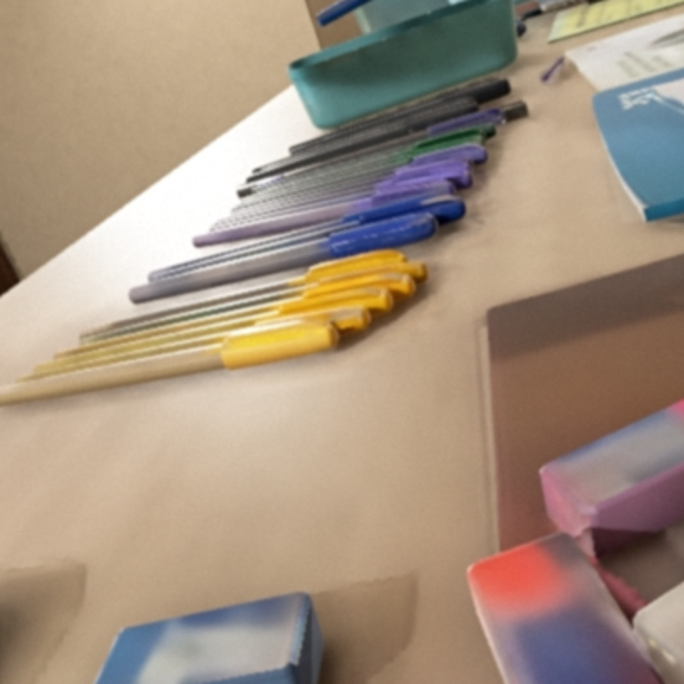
Prompt: If I'm looking through this camera, how far away is the turquoise plastic container at 399,54?
Response: 603 mm

Prompt: Guess how far the surface at 399,376 is from the lens.
Response: 220 mm

Prompt: Straight-line distance, the yellow pen at 284,344 to the turquoise plastic container at 399,54?
Response: 415 mm

Prompt: Work out which of the surface at 642,595 and the yellow pen at 284,344 is closer to the camera.
Response: The surface at 642,595

Prompt: From where this photo was taken, how far away is the surface at 602,666?
Response: 98 mm

Prompt: does the surface at 317,7 sit closer to the lens than the surface at 235,450 does
Response: No

